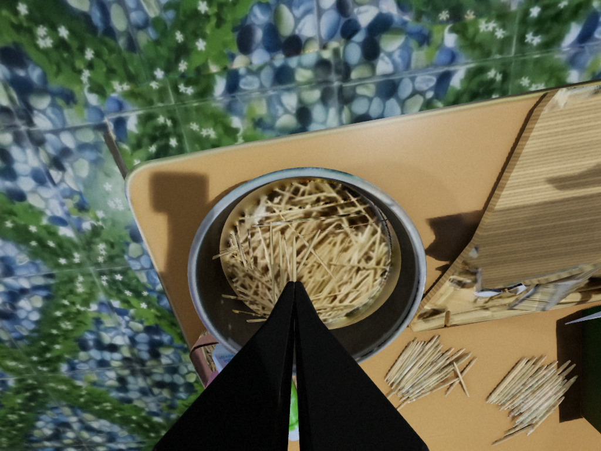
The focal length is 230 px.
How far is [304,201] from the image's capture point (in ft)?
0.39

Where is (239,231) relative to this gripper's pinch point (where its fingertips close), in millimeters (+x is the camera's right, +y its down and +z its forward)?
(-33, -28, 22)

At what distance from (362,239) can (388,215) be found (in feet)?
0.06

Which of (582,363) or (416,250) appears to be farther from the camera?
(582,363)

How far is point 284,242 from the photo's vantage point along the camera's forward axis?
128 millimetres

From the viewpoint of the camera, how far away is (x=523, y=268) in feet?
0.50

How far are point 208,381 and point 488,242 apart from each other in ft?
0.76

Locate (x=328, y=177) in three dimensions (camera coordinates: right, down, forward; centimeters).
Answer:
(1.2, -2.0, 9.5)

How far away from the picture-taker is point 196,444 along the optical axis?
0.120 feet

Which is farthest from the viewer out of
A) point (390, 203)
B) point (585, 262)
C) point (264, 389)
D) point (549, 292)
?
point (585, 262)

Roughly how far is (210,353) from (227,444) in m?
0.17

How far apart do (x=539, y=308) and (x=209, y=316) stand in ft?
0.63

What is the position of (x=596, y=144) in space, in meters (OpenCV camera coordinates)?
(0.167, -0.046, 0.128)

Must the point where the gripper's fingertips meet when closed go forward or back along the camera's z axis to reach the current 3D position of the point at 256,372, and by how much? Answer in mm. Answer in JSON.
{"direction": "back", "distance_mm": 59}

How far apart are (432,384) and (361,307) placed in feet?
0.40

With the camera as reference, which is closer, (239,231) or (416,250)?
(416,250)

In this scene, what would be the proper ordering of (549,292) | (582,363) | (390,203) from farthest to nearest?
(582,363)
(549,292)
(390,203)

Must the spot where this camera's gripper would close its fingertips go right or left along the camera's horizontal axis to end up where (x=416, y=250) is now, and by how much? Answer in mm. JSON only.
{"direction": "right", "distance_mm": 56}

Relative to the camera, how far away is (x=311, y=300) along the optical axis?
0.480 feet

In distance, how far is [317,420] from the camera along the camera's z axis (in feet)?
0.13

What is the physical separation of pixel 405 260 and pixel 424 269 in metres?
0.01

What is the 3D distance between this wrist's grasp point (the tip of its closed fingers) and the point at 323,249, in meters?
0.03

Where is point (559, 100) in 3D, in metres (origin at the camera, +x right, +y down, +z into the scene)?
(0.139, -0.067, 0.121)

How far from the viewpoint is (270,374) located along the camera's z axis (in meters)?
0.05

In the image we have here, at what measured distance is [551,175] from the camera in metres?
0.13

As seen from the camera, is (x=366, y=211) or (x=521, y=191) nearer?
(x=366, y=211)

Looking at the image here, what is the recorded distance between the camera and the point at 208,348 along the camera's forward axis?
17.8 cm
